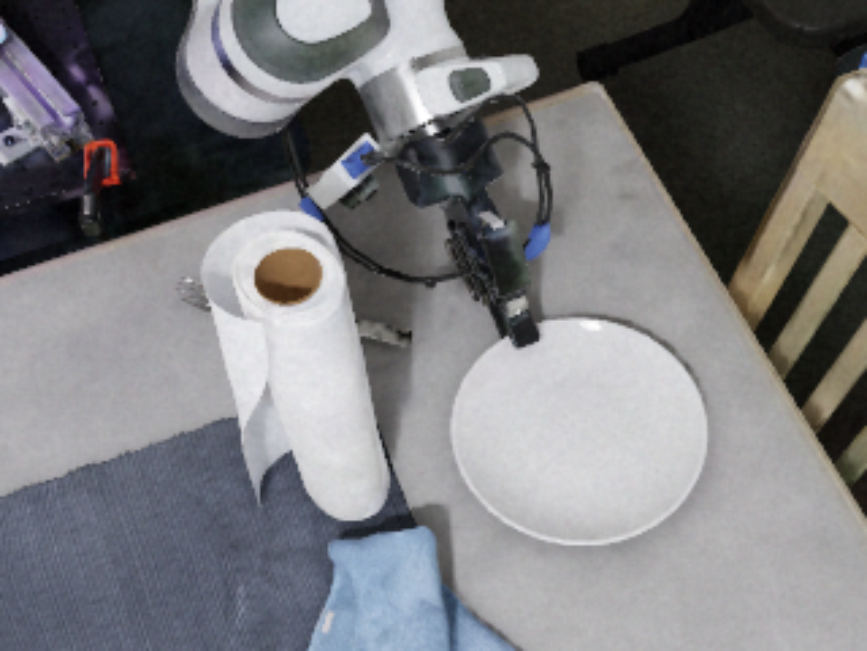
Input: Give me the width of the white paper towel roll, please.
Output: 8.2 cm
Input: Where along the depth axis is the white plate @ (x=543, y=408), counting from the camera?
Output: 99.0 cm
Input: Teleop here, how wide is the white plate @ (x=543, y=408) so I can set the jaws?
Output: 19.7 cm
Input: Say which is nearer to the lens: the blue cloth or the white paper towel roll.
Output: the white paper towel roll
